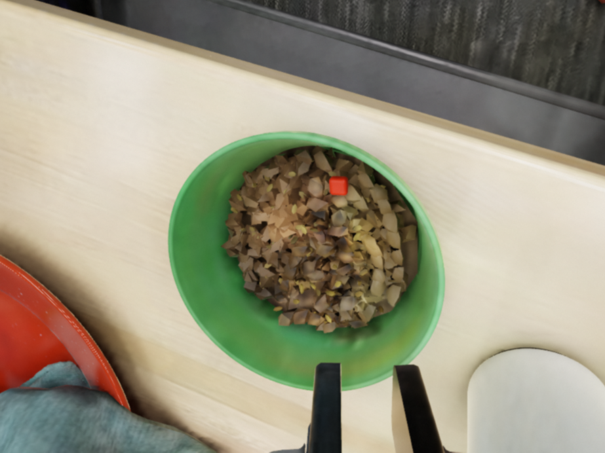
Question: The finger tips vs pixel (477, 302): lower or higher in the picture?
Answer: Lower

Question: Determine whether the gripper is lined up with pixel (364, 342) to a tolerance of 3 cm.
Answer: No

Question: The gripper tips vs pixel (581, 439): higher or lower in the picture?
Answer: Higher

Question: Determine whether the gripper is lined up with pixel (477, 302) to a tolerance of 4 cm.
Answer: No

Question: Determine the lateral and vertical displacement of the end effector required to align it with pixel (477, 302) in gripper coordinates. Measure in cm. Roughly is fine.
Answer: Right by 6 cm; down by 3 cm

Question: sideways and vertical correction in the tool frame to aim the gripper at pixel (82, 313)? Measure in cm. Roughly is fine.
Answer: Left by 18 cm; down by 8 cm

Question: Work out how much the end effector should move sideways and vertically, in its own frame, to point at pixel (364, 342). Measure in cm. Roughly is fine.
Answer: Right by 1 cm; down by 4 cm

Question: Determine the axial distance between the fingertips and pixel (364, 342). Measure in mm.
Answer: 85 mm

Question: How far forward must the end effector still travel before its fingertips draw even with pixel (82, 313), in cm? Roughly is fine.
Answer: 17 cm

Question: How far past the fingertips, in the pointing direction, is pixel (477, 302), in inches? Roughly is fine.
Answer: 4 in

